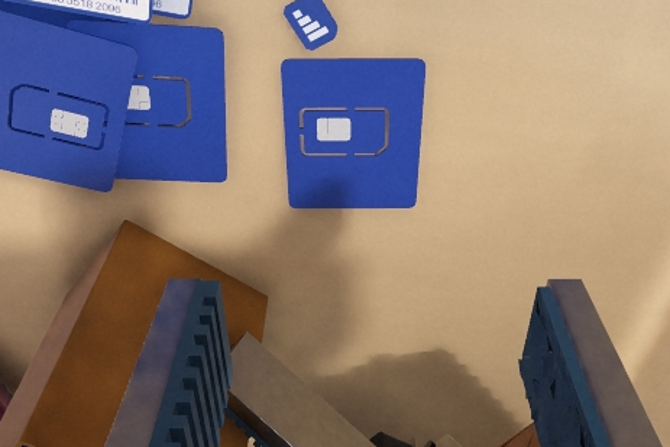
the blue sim card near (391, 75) vs the spot at pixel (44, 141) gripper proximity = the blue sim card near (391, 75)
